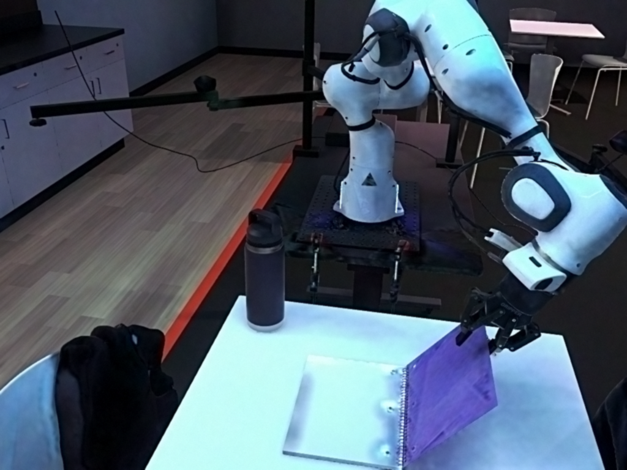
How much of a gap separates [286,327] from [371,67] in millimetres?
601

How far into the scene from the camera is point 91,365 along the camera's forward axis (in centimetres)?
113.8

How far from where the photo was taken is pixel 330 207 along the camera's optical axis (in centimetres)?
165.9

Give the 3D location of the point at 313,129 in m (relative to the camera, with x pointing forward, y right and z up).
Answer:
(2.327, 0.001, 0.415)

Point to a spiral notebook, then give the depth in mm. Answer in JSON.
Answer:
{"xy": [346, 415], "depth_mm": 1084}

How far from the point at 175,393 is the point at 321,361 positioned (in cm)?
32.4

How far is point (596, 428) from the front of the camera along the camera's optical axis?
109.4 cm

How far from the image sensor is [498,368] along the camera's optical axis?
4.029 ft

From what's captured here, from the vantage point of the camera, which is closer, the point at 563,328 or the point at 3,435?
the point at 3,435

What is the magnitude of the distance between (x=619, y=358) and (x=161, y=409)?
6.399 ft

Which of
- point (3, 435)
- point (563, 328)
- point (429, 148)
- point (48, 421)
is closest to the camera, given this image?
point (3, 435)

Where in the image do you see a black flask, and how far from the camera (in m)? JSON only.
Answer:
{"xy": [270, 285], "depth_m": 1.259}

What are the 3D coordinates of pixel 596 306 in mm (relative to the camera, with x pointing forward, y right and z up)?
(2732, 1302, -332)

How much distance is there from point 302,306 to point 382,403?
368 mm

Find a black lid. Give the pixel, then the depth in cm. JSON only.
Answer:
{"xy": [259, 232], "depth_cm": 121.4}

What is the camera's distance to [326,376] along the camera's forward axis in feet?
3.861

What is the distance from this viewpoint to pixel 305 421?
3.504ft

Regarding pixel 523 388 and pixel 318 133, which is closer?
pixel 523 388

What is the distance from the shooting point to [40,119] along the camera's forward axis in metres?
1.248

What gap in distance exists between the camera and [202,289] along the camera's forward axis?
2.782 metres
